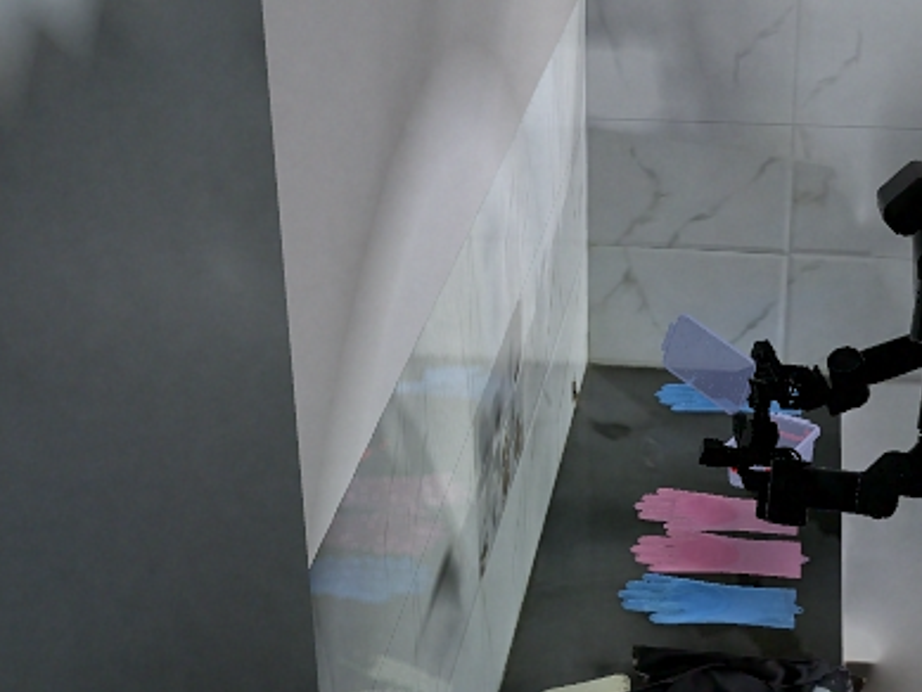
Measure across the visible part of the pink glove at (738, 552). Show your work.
Actual size ≈ 33.1 cm
Edges: (631, 549), (803, 555)
Apparent size = √((803 − 631)² + (555 − 549)²) = 172 px
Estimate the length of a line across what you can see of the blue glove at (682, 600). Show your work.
Actual size ≈ 32.9 cm
Edges: (616, 593), (794, 613)
Apparent size = √((794 − 616)² + (613 − 593)²) = 179 px
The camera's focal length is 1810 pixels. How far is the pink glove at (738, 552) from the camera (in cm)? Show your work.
Depth = focal length × actual size ÷ apparent size = 1810 × 33.1 ÷ 172 = 348.3 cm
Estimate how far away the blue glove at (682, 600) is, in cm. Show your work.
Depth = focal length × actual size ÷ apparent size = 1810 × 32.9 ÷ 179 = 332.7 cm
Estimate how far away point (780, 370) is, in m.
3.824
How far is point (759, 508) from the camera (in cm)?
338.9
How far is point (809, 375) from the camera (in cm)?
380.3
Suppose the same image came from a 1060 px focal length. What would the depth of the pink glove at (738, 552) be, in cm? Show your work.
Depth = focal length × actual size ÷ apparent size = 1060 × 33.1 ÷ 172 = 204.0 cm
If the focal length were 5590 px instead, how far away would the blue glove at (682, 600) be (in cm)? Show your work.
Depth = focal length × actual size ÷ apparent size = 5590 × 32.9 ÷ 179 = 1027.4 cm
